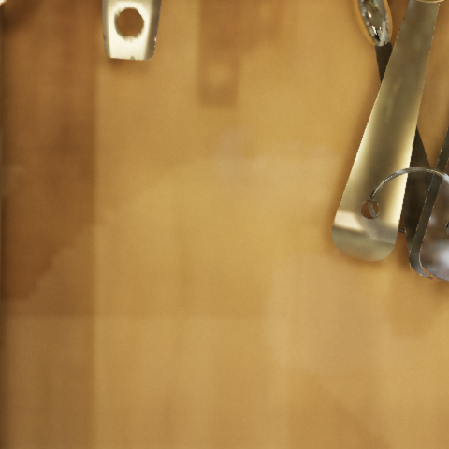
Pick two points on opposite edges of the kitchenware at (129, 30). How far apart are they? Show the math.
Physical size: about 1.6 cm
Endpoints: (103, 30), (157, 30)
Size in the image = 157 - 103 = 54 px
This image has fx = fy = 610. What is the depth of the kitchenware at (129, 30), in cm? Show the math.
Distance = focal length * physical size / size in the image = 610 * 1.6 / 54 = 18.1 cm
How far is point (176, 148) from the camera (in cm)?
21.9
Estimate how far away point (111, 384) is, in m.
0.217
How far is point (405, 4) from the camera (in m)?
0.217
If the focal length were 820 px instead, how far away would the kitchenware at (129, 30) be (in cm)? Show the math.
Distance = focal length * physical size / size in the image = 820 * 1.6 / 54 = 24.3 cm
